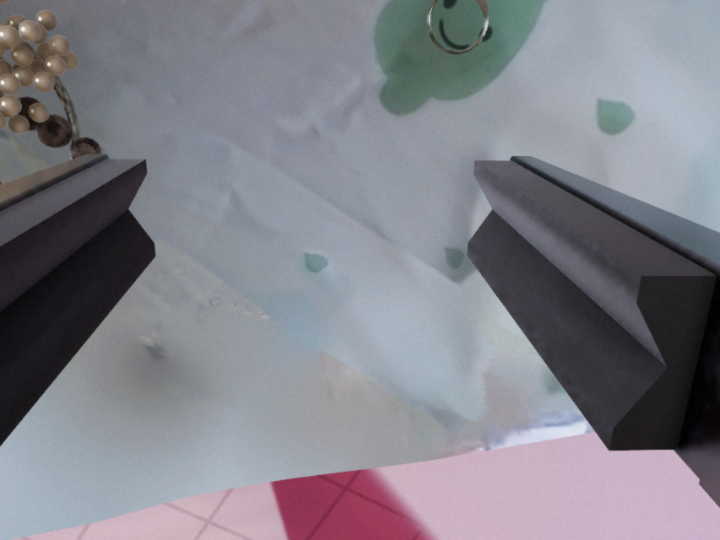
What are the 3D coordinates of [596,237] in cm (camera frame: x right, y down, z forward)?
(2.8, -0.4, 7.1)

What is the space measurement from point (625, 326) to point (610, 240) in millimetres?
10

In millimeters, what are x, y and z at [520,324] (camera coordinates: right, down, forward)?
(25, 8, 94)

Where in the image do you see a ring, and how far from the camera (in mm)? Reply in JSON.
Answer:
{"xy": [485, 11], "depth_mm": 193}

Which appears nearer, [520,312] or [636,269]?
[636,269]

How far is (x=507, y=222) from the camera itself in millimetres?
114

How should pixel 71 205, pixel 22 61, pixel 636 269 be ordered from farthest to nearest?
pixel 22 61, pixel 71 205, pixel 636 269

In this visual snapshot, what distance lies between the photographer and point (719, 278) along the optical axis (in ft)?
0.192

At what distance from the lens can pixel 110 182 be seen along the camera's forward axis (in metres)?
0.097

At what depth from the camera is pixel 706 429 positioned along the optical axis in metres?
0.061

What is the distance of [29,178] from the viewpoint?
0.094 metres

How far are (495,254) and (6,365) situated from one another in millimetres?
80

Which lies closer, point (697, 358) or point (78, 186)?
point (697, 358)

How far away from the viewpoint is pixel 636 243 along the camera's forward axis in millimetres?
69

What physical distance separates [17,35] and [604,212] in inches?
5.94

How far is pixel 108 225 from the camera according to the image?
0.357 feet

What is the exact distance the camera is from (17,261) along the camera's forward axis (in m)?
0.067
